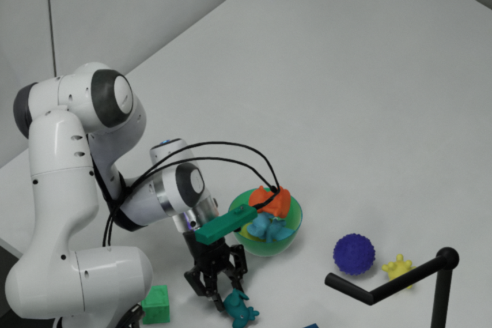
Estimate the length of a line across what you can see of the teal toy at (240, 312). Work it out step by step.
Real span: about 6.6 cm
Edge pixels: (228, 295), (247, 322)
Apparent span = sqrt((247 - 228)^2 + (322 - 295)^2) = 33 px
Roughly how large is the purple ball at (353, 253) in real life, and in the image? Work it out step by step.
Real span: about 8.1 cm
Edge pixels: (337, 266), (370, 242)
Apparent span = sqrt((370 - 337)^2 + (266 - 242)^2) = 41 px
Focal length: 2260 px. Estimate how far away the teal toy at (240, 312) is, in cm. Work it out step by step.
Distance = focal length * real span / apparent span = 2260 * 6.6 / 33 = 452.0 cm
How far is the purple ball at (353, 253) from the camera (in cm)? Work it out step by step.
Distance = focal length * real span / apparent span = 2260 * 8.1 / 41 = 446.5 cm
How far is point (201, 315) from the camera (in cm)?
450.3
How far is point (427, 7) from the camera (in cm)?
511.7
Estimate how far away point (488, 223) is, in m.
4.679
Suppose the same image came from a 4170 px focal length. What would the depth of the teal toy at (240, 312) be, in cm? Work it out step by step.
Distance = focal length * real span / apparent span = 4170 * 6.6 / 33 = 834.0 cm
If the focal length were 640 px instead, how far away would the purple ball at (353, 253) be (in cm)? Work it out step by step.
Distance = focal length * real span / apparent span = 640 * 8.1 / 41 = 126.4 cm
